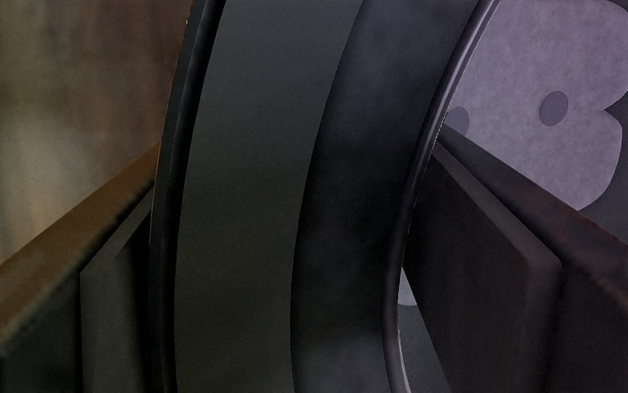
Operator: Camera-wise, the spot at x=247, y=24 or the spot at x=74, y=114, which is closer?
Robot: the spot at x=247, y=24
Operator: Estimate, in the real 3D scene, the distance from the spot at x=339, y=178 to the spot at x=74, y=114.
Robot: 12.4 centimetres
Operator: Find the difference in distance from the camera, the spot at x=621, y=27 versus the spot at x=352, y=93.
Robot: 11.9 centimetres
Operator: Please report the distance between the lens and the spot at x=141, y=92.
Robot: 16.0 centimetres
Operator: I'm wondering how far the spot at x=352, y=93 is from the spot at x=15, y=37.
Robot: 12.8 centimetres
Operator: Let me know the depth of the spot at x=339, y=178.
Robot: 6.0 centimetres
